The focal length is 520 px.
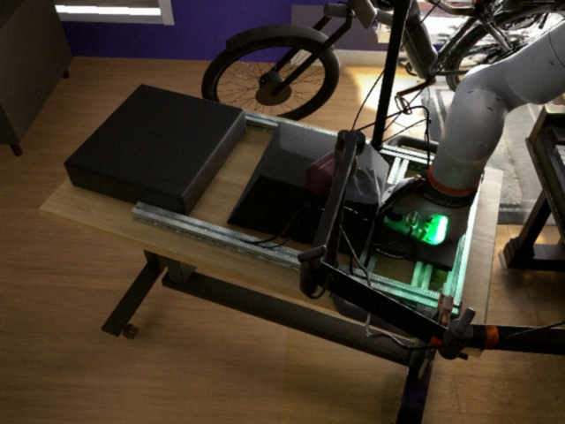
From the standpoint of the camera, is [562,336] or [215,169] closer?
[562,336]

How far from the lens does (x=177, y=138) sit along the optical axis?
1460 millimetres

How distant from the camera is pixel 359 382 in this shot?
6.116ft

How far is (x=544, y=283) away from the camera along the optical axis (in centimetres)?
214.5

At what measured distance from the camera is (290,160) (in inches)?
49.57

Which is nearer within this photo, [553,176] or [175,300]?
[553,176]

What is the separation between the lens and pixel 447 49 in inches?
100.41

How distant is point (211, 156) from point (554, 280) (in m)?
1.574

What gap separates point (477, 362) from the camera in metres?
1.911

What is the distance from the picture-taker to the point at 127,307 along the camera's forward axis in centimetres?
192.9

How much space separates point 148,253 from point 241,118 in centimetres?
69.8

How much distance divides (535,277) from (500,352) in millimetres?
413

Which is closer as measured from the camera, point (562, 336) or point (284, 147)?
point (562, 336)

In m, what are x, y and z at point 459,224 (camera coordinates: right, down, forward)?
(0.422, 0.031, 1.241)

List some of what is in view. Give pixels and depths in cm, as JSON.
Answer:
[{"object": "bicycle", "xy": [326, 48], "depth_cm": 226.6}, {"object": "piano", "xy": [547, 259], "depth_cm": 205.9}, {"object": "flat black box", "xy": [148, 147], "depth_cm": 143.4}]

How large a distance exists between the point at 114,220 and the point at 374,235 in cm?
67.8

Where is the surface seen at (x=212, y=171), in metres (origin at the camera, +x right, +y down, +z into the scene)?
(-0.195, -0.112, 1.445)

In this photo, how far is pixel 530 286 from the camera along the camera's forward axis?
213.4 centimetres
